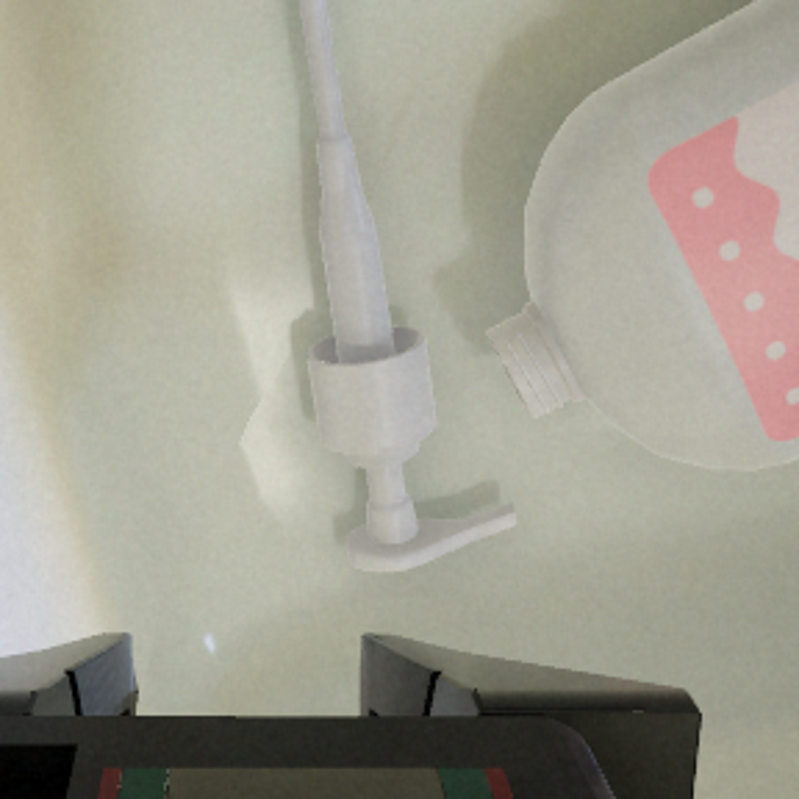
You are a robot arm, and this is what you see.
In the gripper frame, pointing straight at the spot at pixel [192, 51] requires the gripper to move up.
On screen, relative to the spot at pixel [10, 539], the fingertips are lower.
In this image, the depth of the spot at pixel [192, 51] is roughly 30.1 cm.
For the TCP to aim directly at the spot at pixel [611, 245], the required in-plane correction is 7.5 cm to the right and 5.2 cm up.
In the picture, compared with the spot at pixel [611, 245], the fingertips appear lower.
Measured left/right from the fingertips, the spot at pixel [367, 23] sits 2.8 cm to the right.
